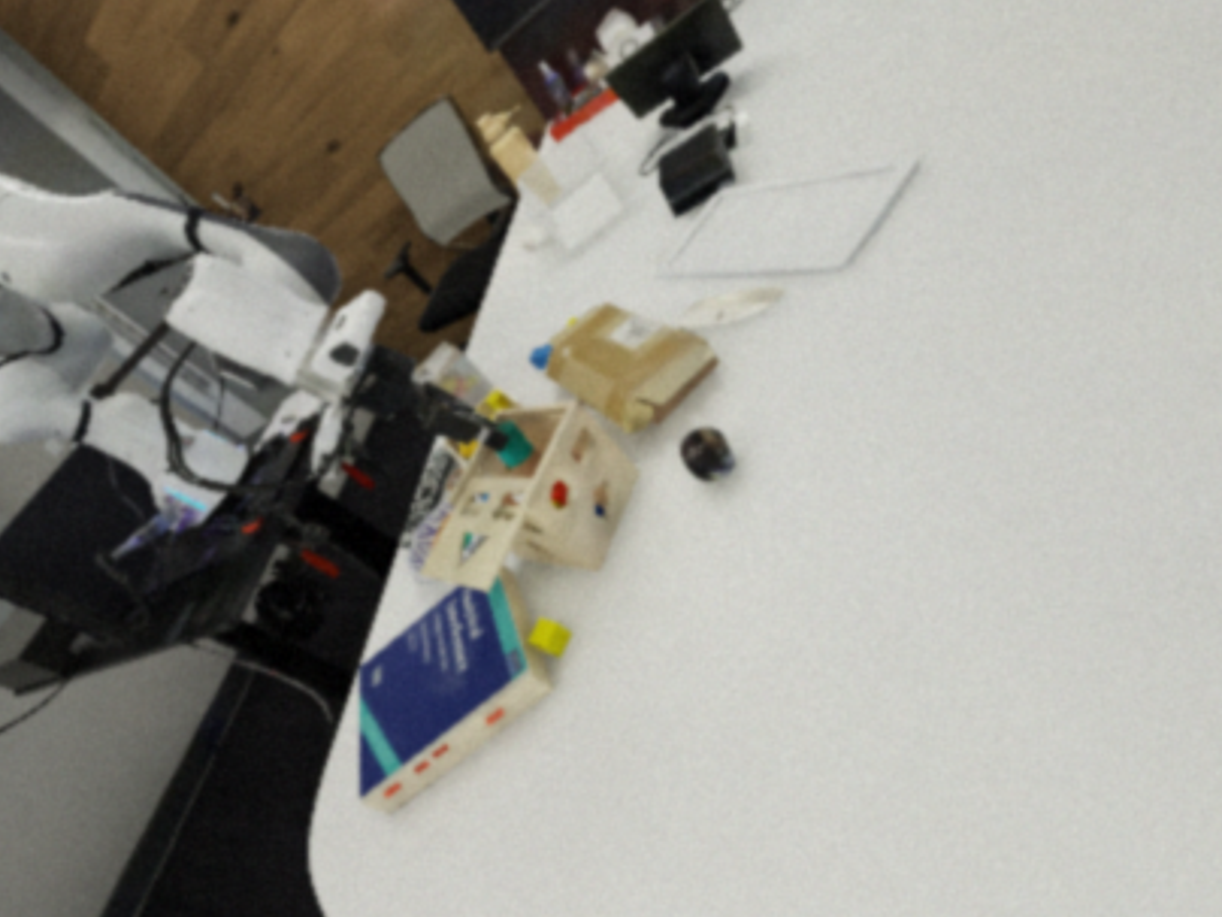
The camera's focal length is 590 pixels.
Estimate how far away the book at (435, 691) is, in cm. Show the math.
Real span ≈ 24.6 cm
Edges: (360, 750), (528, 620)
Apparent span = √((528 − 360)² + (750 − 620)²) = 212 px
Depth = focal length × real span ÷ apparent span = 590 × 24.6 ÷ 212 = 68.5 cm
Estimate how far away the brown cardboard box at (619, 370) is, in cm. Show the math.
Real span ≈ 15.2 cm
Edges: (593, 408), (655, 321)
Apparent span = √((655 − 593)² + (408 − 321)²) = 107 px
Depth = focal length × real span ÷ apparent span = 590 × 15.2 ÷ 107 = 83.8 cm
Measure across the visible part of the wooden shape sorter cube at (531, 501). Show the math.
Real span ≈ 19.4 cm
Edges: (463, 473), (613, 535)
Apparent span = √((613 − 463)² + (535 − 473)²) = 162 px
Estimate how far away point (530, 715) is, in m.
0.61
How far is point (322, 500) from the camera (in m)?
1.19
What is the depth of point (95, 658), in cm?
117.6
